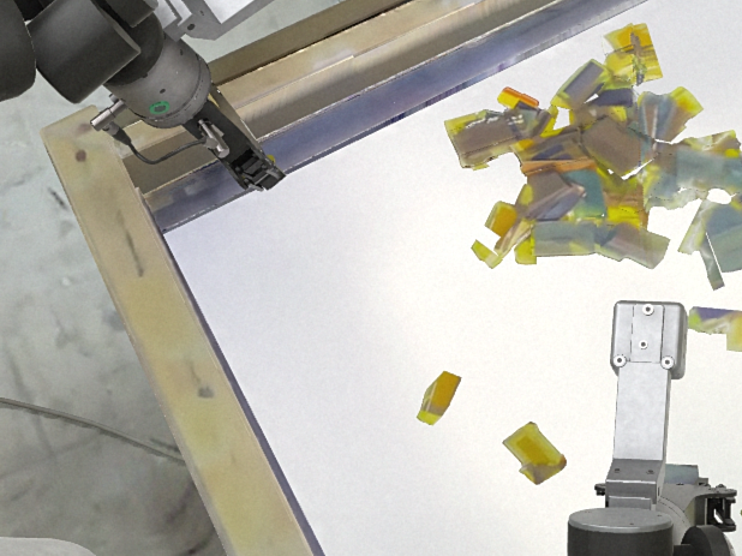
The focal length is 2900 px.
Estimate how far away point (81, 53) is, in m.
1.80
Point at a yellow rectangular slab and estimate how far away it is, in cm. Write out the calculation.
Position in the image: (538, 449)
Edge pixels: (521, 465), (549, 440)
Size in the image = √((549 - 521)² + (465 - 440)²) = 38 px
Real size ≈ 2.5 cm
Depth = focal length × real size / size in the image = 2900 × 2.5 / 38 = 190.8 cm
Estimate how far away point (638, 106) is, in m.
2.04
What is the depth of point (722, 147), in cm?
202.1
